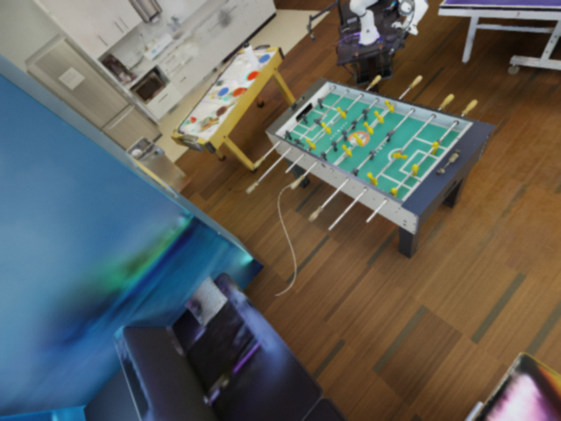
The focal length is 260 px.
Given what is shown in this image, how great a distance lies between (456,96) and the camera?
2.73 metres

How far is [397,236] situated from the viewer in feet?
7.39

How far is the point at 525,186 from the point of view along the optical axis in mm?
2068

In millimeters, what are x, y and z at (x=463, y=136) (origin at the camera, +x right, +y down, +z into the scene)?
(1107, -449, 1545)

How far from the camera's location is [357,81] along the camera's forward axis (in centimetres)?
311.8

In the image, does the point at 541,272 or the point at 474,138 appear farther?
the point at 541,272

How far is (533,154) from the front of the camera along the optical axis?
2162mm

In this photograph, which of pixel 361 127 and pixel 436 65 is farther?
pixel 436 65

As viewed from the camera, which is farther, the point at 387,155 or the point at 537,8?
the point at 537,8

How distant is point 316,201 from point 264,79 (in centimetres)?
161.2

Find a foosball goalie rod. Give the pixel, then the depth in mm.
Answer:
(393, 193), 1562 mm

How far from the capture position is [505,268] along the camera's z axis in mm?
1856

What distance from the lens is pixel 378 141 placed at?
189.9cm

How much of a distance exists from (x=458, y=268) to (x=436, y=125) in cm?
109.1

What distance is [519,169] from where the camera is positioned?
214.6 cm

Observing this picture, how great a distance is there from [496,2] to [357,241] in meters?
2.31

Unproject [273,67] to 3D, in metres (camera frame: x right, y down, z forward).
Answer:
(-0.091, -1.741, 3.119)

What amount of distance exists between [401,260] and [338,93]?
5.134ft
